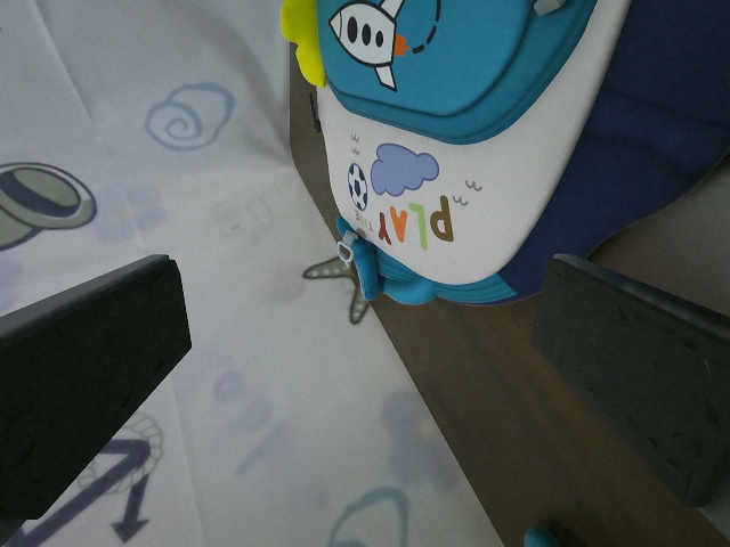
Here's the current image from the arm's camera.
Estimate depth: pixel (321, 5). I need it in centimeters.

22.6

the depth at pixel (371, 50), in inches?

7.6

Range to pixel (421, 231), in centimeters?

23.3

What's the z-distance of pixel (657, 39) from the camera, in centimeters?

10.4

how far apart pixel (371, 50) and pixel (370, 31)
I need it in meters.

0.009

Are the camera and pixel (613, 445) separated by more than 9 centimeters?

Yes.

